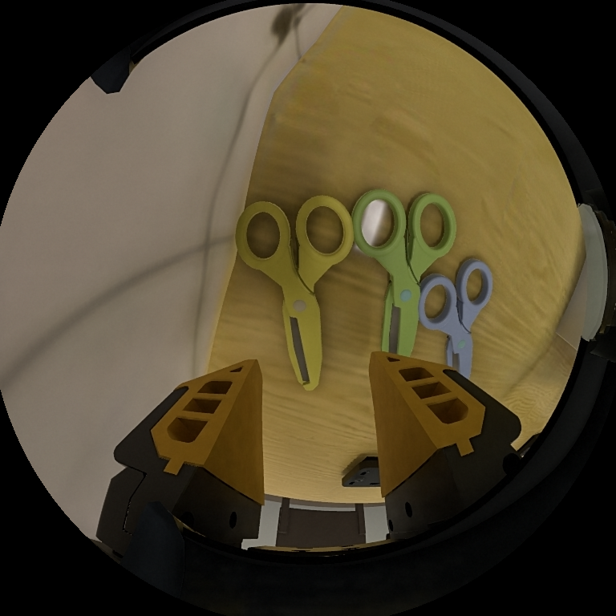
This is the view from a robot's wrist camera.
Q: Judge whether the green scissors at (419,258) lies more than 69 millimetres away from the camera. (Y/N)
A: Y.
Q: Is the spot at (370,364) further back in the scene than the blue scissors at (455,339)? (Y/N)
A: N.
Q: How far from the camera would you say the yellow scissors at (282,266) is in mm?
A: About 116 millimetres.
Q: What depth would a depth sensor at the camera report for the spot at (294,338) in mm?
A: About 138 millimetres.
